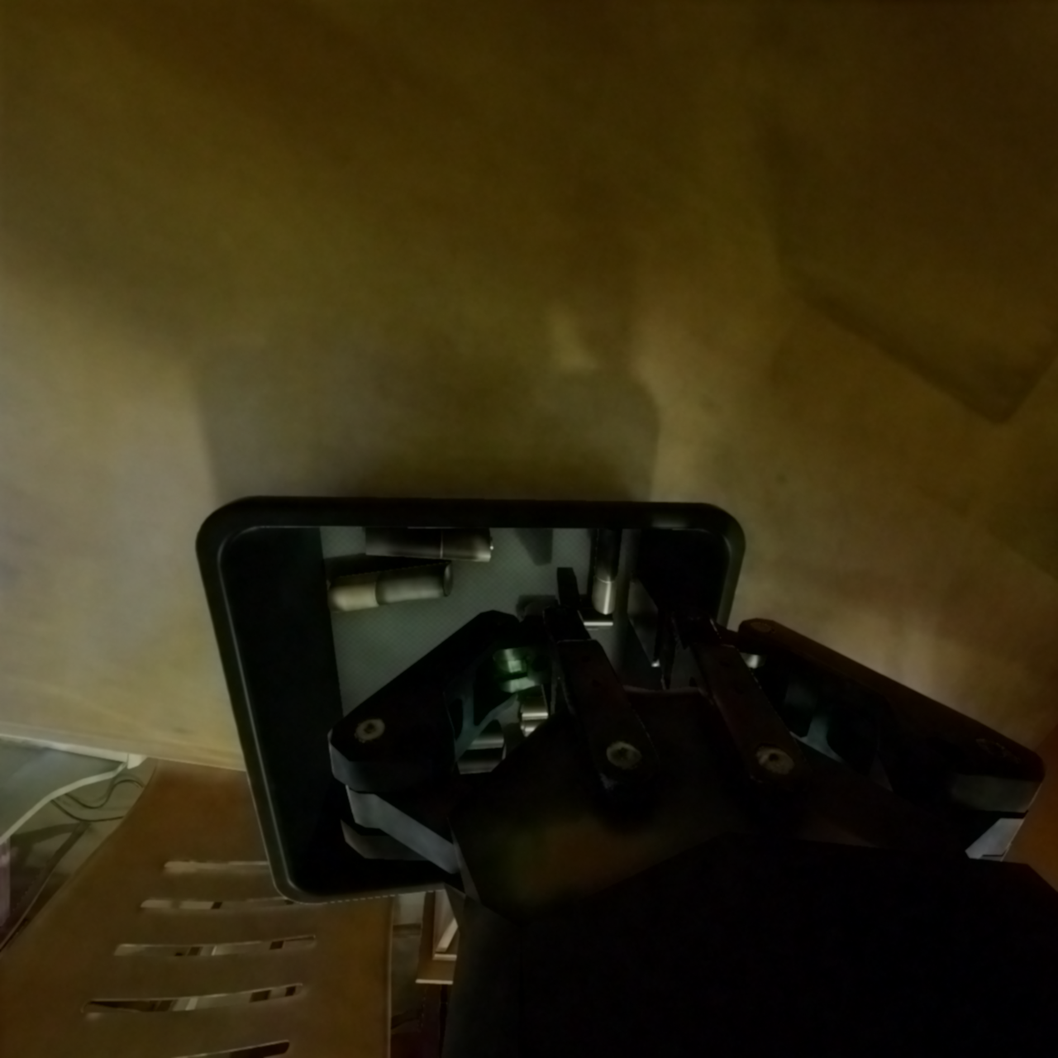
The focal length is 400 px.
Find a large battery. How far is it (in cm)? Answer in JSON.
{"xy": [346, 589], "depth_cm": 16.2}
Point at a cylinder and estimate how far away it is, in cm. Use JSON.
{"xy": [602, 582], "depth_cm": 17.9}
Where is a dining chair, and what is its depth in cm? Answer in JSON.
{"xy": [18, 913], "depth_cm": 95.9}
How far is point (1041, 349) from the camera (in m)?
0.184
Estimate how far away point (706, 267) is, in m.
0.154
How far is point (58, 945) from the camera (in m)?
0.439
